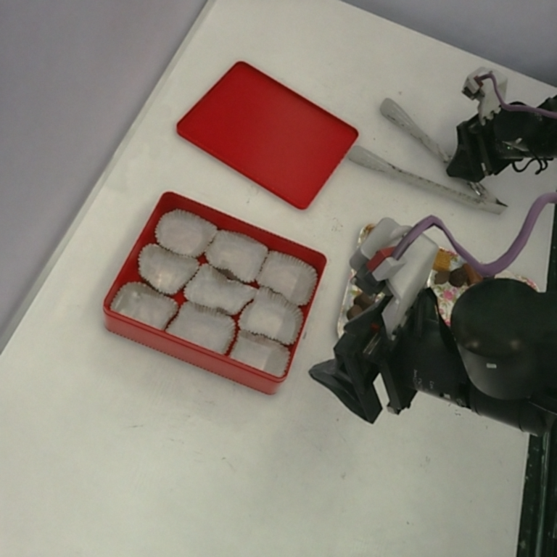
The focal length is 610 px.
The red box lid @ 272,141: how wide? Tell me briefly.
About 25.2 cm across.

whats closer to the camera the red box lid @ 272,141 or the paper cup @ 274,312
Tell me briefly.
The paper cup.

